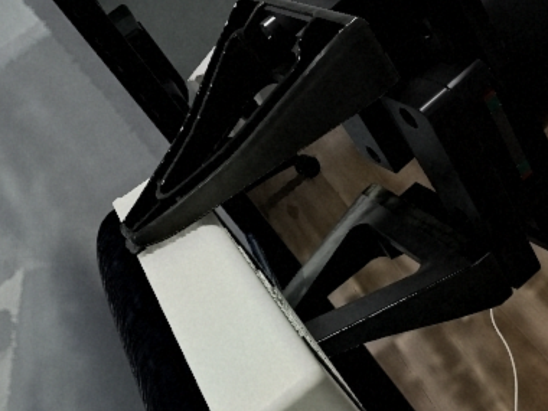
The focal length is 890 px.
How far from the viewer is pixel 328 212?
214.3cm

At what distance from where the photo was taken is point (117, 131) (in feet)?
1.426

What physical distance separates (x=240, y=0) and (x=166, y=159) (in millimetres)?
51

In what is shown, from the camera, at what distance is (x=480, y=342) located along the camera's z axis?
1576 mm

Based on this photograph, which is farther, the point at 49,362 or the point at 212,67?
the point at 212,67

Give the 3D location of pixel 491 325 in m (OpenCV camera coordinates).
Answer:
(0.394, 0.217, 1.593)

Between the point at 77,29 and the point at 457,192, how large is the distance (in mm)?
357

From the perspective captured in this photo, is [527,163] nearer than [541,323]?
Yes

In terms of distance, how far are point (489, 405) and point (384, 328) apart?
129.8cm

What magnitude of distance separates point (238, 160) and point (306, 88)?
0.078ft

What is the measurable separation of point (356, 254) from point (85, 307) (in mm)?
93

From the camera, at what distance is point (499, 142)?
0.740ft

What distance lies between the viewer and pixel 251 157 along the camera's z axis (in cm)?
21.1

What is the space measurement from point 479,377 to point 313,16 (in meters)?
1.397

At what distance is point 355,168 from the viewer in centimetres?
222.0

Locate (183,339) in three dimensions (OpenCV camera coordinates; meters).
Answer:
(-0.019, 0.028, 0.185)

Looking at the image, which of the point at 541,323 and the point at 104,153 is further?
the point at 541,323

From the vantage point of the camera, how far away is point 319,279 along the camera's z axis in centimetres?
27.0

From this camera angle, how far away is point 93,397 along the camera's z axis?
193 millimetres

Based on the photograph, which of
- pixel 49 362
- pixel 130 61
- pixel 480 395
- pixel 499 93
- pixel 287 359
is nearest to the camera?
pixel 287 359

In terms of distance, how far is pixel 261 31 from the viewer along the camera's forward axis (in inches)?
9.42

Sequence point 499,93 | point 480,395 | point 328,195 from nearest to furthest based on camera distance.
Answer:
point 499,93 < point 480,395 < point 328,195

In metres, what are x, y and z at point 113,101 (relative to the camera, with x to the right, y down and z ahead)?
(-0.087, -0.056, 0.482)
